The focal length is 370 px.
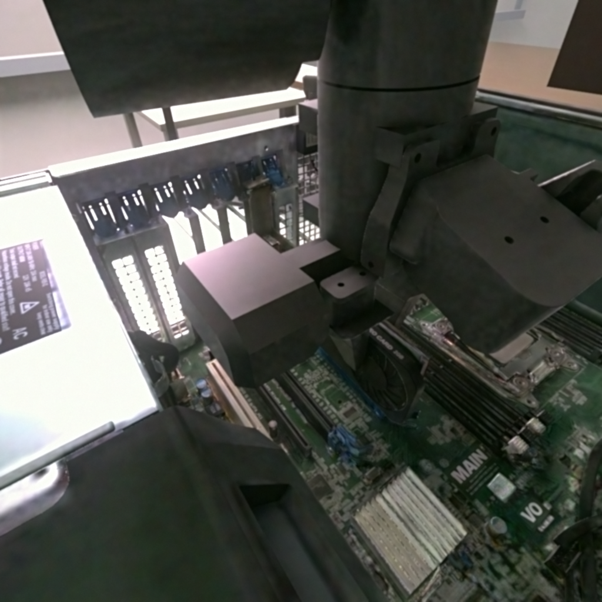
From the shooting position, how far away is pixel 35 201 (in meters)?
0.18

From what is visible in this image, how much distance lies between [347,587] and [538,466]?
0.653 feet

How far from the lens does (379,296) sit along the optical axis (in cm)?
21.3

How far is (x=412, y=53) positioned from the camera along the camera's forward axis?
106 mm

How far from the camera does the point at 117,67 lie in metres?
0.08

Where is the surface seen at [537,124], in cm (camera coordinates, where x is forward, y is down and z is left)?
(29.1, -13.9, -18.7)

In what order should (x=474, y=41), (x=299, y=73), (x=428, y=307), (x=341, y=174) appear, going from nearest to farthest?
(x=474, y=41) → (x=341, y=174) → (x=428, y=307) → (x=299, y=73)

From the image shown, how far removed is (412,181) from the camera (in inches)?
4.76

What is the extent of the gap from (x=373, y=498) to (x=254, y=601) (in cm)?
15.9

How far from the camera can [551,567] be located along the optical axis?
0.18m

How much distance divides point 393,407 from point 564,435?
4.70 inches

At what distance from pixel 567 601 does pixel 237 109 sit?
146.5 centimetres

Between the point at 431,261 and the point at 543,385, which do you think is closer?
the point at 431,261

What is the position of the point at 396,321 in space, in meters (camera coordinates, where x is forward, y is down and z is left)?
(0.209, 0.012, -0.054)

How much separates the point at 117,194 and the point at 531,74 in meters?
1.93

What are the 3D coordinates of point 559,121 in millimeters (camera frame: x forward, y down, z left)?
(278, -136, -195)

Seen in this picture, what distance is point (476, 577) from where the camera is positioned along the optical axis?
183mm

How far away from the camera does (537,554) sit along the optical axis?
0.19 metres

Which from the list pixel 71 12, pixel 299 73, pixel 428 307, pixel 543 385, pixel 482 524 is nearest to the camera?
pixel 71 12

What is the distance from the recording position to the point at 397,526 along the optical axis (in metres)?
0.19

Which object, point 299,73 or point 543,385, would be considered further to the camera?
point 299,73

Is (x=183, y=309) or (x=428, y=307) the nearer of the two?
(x=183, y=309)

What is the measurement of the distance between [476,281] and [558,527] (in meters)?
0.18
